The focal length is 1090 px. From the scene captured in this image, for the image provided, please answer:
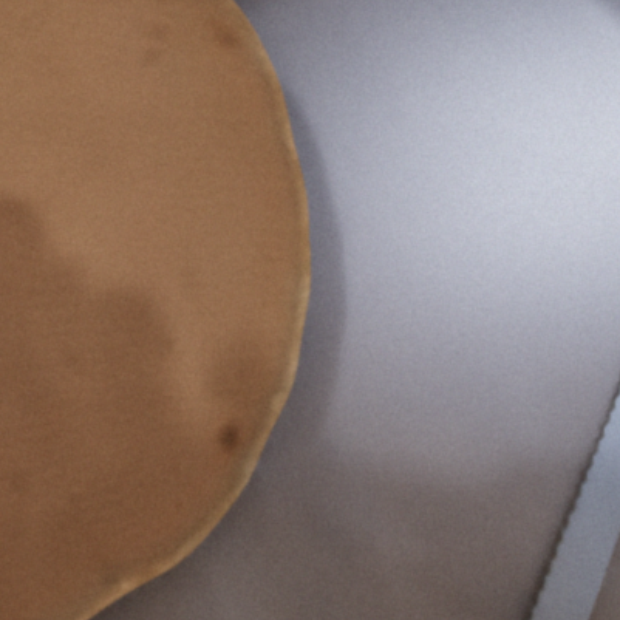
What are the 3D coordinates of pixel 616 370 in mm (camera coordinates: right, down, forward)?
(93, 19, 335)

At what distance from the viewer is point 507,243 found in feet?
1.029

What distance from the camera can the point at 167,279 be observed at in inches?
8.65

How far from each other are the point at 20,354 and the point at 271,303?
5.5 cm

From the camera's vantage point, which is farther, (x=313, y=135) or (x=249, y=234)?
(x=313, y=135)

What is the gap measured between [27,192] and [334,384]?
10.1 cm

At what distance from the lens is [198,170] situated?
22.5 cm

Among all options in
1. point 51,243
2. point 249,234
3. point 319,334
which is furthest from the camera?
point 319,334

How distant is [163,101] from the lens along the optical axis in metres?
0.221

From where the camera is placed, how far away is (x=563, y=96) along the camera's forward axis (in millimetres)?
330

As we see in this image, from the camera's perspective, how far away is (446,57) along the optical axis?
30.5 centimetres

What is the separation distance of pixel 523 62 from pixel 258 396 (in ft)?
0.486

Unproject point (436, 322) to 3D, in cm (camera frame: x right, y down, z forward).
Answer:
(3.4, 0.3, 29.7)

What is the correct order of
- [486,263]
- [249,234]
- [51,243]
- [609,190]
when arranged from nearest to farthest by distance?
[51,243], [249,234], [486,263], [609,190]

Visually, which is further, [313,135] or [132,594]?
[313,135]

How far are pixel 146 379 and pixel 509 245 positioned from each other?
0.137 m

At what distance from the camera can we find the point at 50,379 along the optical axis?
206 millimetres

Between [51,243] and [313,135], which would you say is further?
[313,135]

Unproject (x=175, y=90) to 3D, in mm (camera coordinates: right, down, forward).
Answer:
(-27, -45, 223)

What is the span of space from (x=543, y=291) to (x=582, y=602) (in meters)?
0.091

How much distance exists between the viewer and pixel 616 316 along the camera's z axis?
33.7 cm

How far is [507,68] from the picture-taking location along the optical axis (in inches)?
12.53

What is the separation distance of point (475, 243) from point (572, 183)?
0.044 m
